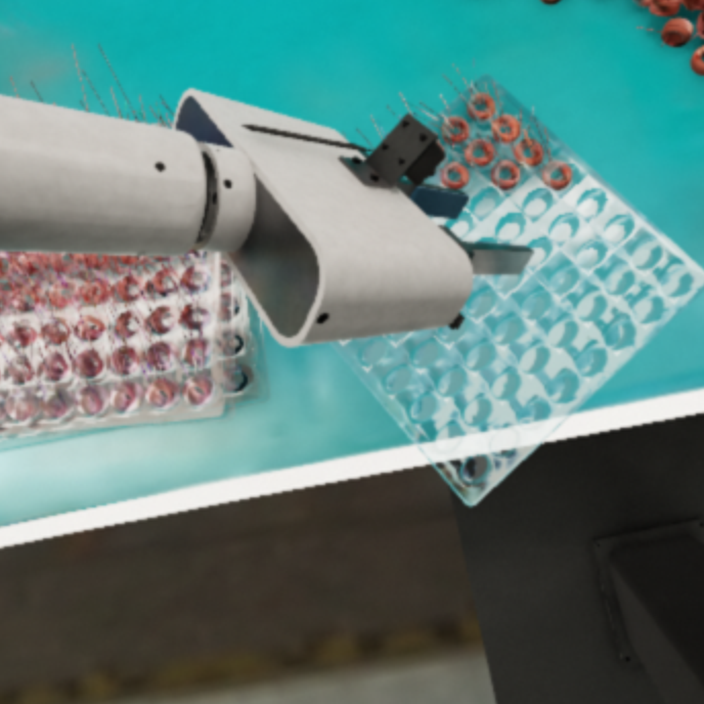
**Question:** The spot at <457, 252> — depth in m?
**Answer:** ~0.237m

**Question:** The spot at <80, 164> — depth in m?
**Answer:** ~0.179m

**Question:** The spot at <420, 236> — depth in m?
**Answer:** ~0.233m

